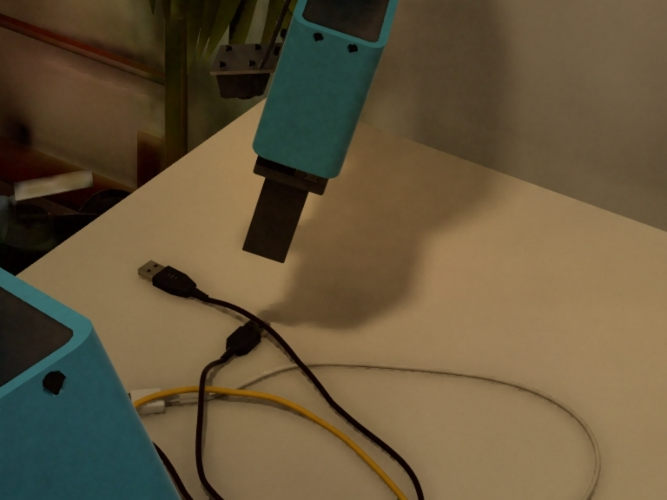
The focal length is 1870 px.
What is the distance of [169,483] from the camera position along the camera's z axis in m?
0.41

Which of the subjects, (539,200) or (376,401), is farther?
(539,200)

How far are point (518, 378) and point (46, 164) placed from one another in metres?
0.73

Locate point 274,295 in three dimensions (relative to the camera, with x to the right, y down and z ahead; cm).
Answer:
(-3.4, 2.7, 109.3)

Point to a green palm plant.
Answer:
[210, 23]

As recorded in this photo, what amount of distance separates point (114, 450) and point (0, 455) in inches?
1.00

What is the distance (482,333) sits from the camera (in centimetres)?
107.4

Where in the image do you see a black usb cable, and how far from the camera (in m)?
(250, 332), 1.051 m

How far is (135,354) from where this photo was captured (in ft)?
3.41

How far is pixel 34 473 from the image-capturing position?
1.255 ft

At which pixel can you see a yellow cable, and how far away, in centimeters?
[351,444], 97.9 centimeters

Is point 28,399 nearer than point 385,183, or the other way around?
point 28,399

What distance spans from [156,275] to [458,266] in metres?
0.18

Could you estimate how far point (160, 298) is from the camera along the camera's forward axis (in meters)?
1.08

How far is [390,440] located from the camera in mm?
989

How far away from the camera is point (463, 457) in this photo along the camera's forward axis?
98.1 centimetres

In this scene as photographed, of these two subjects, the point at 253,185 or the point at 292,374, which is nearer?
the point at 292,374

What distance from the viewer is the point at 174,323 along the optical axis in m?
1.06

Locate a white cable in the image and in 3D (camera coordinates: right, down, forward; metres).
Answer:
[451, 372], at (0.065, 0.068, 1.037)

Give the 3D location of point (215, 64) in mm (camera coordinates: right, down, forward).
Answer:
(-62, -98, 984)

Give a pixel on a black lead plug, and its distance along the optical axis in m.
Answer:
(161, 279), 1.087 m

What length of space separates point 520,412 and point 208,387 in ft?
0.56
